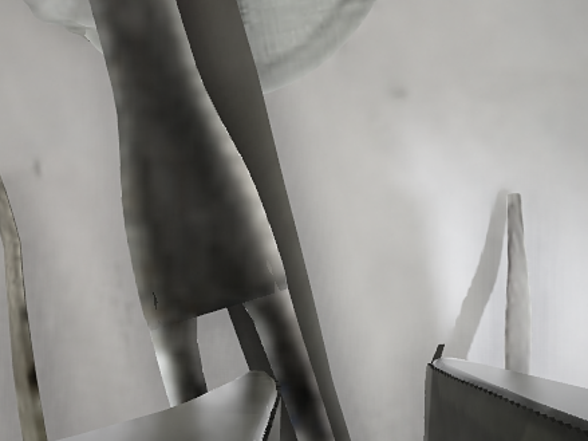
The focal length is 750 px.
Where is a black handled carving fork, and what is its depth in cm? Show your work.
Location: (169, 216)
Edge pixels: (134, 275), (273, 233)
Span in pixels = √((273 − 134)² + (275 − 233)²) = 145 px
Physical span ≈ 1.8 cm
Depth = focal length × physical span / span in pixels = 750 × 1.8 / 145 = 9.3 cm
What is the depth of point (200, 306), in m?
0.09
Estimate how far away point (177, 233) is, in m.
0.09
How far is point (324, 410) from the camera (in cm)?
9.8
